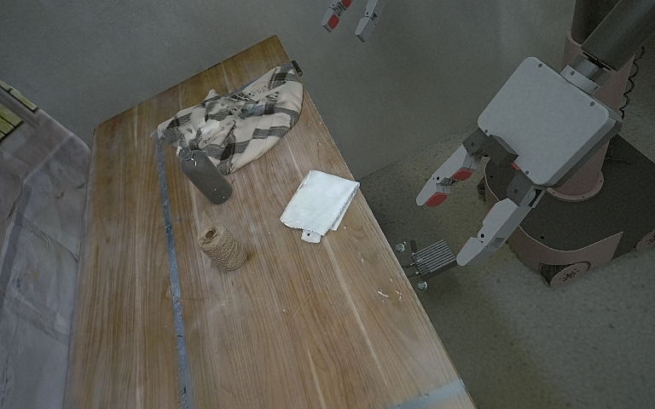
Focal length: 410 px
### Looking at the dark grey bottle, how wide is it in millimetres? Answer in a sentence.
The true width of the dark grey bottle is 65 mm.

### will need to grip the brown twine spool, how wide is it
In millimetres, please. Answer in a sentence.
A grasp on the brown twine spool requires a jaw opening of about 67 mm.

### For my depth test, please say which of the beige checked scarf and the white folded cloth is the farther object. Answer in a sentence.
Ranking the beige checked scarf and the white folded cloth by depth, the farther comes out as the beige checked scarf.

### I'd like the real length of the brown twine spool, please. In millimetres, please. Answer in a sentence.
Taking its longest dimension, the brown twine spool measures about 121 mm.

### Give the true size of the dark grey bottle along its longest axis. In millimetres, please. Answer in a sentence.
Based on the photo, the length of the dark grey bottle is estimated at 168 mm.

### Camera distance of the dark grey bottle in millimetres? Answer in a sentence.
From the look of it, the dark grey bottle is 941 mm from the camera.

